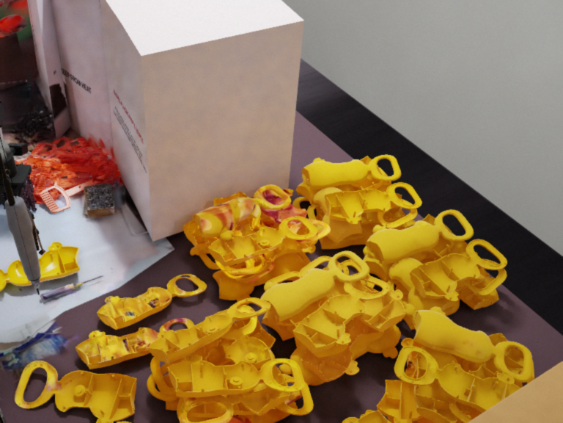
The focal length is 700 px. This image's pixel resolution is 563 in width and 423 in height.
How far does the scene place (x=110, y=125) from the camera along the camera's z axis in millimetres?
1707

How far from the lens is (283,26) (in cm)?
139.0

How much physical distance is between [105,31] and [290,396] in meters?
0.857

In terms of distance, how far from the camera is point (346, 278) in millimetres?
1355

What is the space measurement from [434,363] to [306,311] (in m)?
0.268

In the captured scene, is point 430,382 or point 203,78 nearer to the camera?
point 430,382

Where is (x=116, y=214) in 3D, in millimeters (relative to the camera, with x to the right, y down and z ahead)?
(-385, 6, 1632)

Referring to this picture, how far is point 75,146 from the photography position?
5.960ft

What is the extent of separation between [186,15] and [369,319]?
0.698m

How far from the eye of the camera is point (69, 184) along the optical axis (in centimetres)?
167.8

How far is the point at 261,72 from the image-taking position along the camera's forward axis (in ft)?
4.688

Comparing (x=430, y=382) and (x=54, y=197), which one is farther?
(x=54, y=197)

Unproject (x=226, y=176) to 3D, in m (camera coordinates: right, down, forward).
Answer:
(-0.123, -0.077, 1.550)

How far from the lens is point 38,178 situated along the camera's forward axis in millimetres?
1680

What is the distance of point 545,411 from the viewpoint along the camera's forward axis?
78.1cm

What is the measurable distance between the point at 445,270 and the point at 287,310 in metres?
0.339

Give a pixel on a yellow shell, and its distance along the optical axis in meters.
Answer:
(138, 306), 1.419 meters

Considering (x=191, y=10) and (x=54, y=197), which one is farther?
(x=54, y=197)
